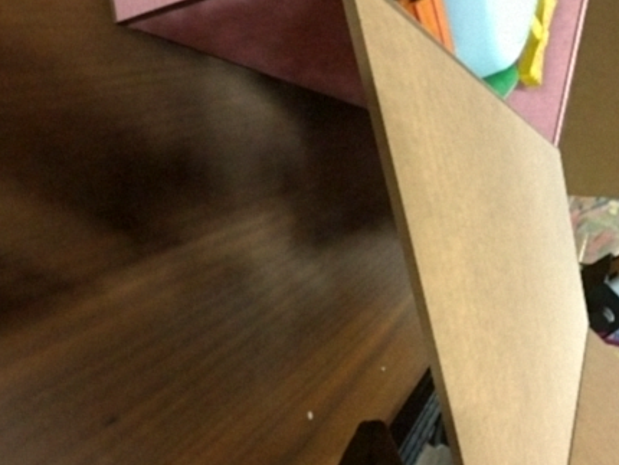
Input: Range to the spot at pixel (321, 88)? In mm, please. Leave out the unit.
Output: 163
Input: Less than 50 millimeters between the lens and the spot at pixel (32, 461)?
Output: no
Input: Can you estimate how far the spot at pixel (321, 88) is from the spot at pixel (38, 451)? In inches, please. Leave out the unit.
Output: 6.1
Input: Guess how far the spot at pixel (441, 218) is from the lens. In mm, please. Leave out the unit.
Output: 77
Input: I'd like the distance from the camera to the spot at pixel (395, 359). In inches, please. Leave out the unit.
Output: 10.5
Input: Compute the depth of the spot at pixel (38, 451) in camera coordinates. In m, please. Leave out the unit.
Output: 0.105
